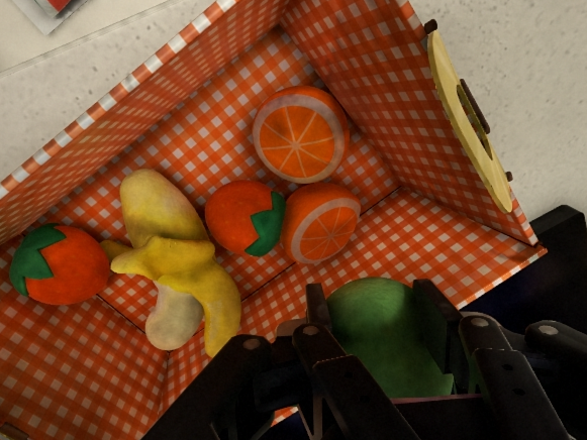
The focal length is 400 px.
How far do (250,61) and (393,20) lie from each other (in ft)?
0.333

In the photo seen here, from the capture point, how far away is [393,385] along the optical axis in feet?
0.461

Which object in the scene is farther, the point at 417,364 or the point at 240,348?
the point at 417,364

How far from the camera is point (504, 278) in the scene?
0.205 metres

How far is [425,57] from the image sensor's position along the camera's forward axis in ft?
0.516

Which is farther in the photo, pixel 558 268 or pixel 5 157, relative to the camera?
pixel 558 268

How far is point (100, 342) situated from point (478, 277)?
0.772 ft

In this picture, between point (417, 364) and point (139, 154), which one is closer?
point (417, 364)

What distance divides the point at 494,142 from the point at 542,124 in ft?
0.118

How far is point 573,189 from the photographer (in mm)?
312

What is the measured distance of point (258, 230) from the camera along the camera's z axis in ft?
0.744

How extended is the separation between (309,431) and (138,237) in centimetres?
15.5

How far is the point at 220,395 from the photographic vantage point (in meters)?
0.097

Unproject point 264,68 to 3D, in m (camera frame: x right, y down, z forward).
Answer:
(-0.017, -0.088, 0.236)

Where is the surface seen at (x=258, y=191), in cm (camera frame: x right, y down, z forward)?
(-2.1, -1.7, 23.4)

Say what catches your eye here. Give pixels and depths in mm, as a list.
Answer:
- banana plush toy [178, 260]: 220 mm
- red plush toy [52, 250]: 223 mm
- orange half plush toy [305, 224]: 234 mm

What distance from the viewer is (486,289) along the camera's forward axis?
206 mm

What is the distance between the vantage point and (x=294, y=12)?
20.3 cm
